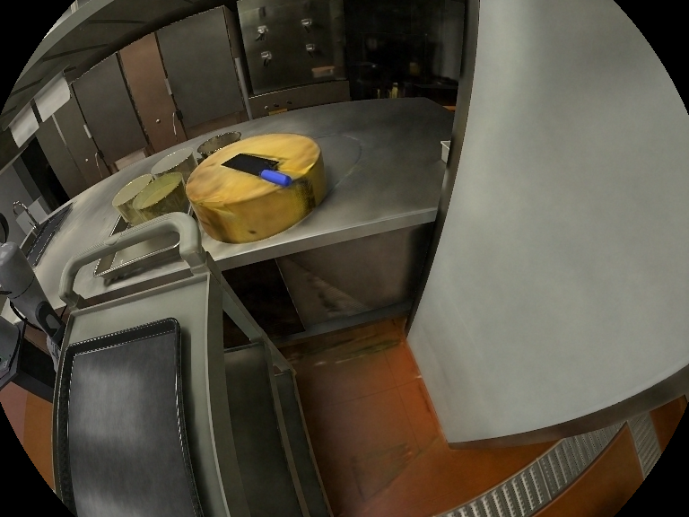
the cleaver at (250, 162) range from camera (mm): 663
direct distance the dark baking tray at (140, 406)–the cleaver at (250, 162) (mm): 653
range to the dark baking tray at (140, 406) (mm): 296
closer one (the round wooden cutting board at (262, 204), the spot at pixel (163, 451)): spot at pixel (163, 451)
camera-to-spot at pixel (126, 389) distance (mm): 312
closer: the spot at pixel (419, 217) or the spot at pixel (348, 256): spot at pixel (419, 217)
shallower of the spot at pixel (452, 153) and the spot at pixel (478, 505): spot at pixel (452, 153)
